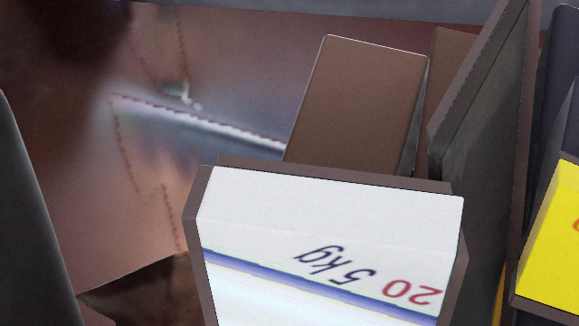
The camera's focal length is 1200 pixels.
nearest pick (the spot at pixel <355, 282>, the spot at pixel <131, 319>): spot at pixel <355, 282>
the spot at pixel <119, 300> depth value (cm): 98.4
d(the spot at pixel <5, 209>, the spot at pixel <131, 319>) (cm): 32.8
